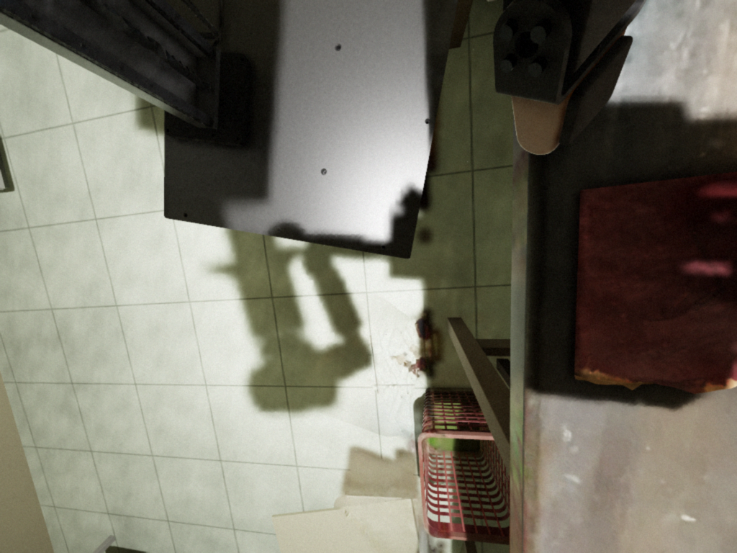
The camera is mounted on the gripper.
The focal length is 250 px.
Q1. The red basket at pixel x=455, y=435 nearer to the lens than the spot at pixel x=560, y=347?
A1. Nope.

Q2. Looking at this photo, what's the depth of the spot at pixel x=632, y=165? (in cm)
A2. Approx. 10.8 cm.

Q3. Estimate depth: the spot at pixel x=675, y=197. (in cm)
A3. Approx. 10.2 cm.

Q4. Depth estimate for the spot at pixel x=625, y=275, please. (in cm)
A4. Approx. 11.1 cm.

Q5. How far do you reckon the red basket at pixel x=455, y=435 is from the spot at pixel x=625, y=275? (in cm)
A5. Approx. 73.8 cm.

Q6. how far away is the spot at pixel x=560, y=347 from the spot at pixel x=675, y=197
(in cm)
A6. Approx. 7.8 cm.

